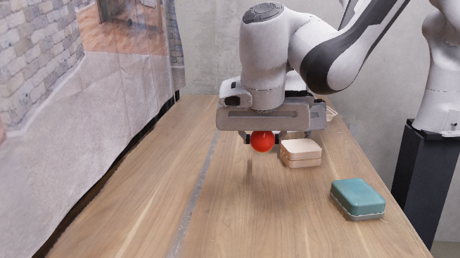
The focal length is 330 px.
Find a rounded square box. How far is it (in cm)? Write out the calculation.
Pixel: (305, 157)
Edge pixels: (280, 153), (321, 153)
Size in pixels = 321 - 280 = 41 px
Actual size ~ 12.0 cm
Distance from the camera = focal length * actual size / size in pixels = 330 * 12.0 / 41 = 96.6 cm
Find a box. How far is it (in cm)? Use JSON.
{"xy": [356, 218], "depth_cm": 67.0}
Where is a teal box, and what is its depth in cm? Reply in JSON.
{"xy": [359, 202], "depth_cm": 66.6}
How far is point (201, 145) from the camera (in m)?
1.06
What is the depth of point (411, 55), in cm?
153.6
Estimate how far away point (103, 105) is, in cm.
77.7
